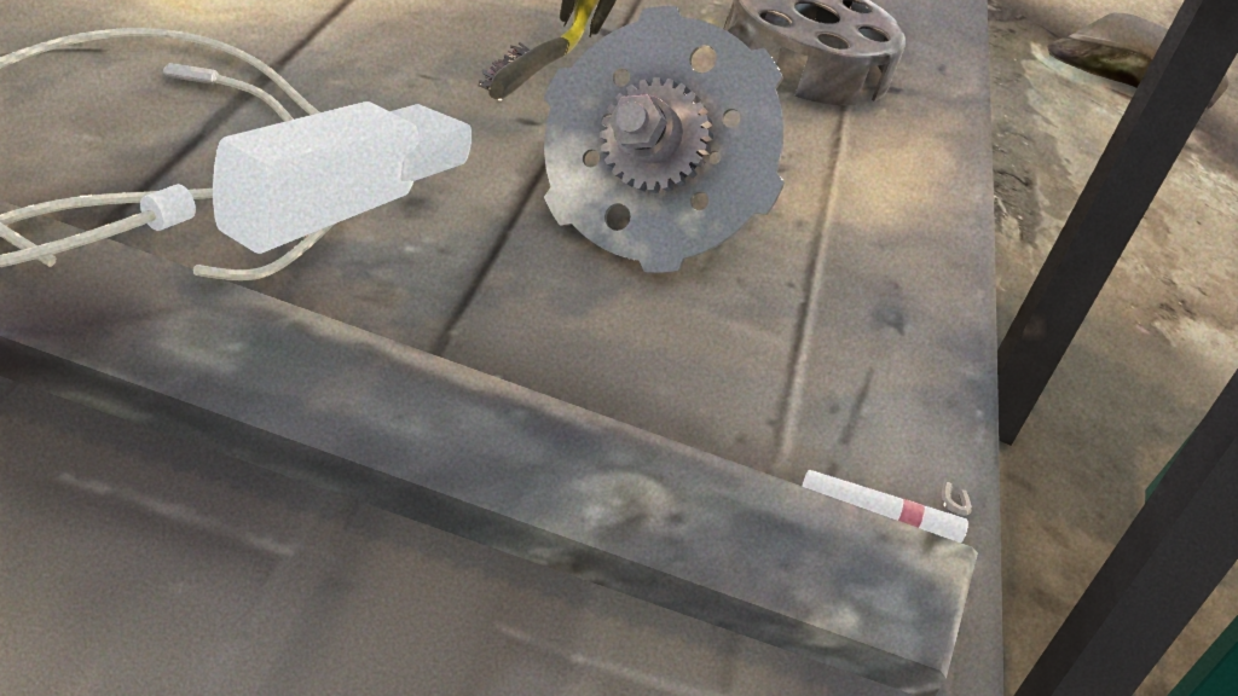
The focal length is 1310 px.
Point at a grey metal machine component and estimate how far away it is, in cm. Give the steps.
Position in the image: (671, 163)
Edges: (664, 6), (664, 272)
Apparent size = 272 - 6 = 266 px
True size: about 11.2 cm
Distance from the camera = focal length * true size / apparent size = 1310 * 11.2 / 266 = 55.2 cm
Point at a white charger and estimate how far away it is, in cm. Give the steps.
Position in the image: (267, 168)
Edges: (327, 111), (353, 216)
Apparent size = sqrt((353 - 327)^2 + (216 - 111)^2) = 108 px
True size: about 4.0 cm
Distance from the camera = focal length * true size / apparent size = 1310 * 4.0 / 108 = 48.5 cm
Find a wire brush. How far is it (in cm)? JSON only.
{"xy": [497, 87], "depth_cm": 56.3}
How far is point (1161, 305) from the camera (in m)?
1.851
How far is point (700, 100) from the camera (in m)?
0.540
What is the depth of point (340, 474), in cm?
41.1
